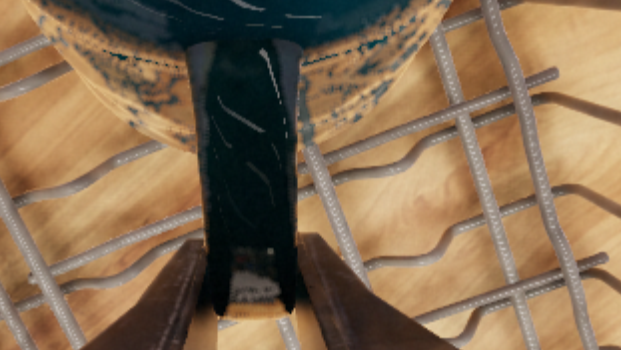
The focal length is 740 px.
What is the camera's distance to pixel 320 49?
0.310ft

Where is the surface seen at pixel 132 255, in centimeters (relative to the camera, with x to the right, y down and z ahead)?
(-5.4, 2.4, 22.0)

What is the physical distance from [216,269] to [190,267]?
17 mm

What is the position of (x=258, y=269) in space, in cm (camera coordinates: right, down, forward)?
(-0.8, 1.4, 10.9)

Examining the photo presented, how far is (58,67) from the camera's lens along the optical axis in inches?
7.60

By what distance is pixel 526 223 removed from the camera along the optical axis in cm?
24.0

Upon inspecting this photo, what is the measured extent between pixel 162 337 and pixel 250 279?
0.064 ft

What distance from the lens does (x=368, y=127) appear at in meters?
0.223

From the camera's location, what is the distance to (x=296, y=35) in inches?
3.58

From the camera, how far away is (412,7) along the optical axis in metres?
0.097

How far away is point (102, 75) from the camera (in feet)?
0.402

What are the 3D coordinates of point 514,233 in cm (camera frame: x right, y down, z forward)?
(6.4, 1.9, 24.0)

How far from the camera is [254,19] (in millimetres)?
88

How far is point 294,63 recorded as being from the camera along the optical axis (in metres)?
0.093
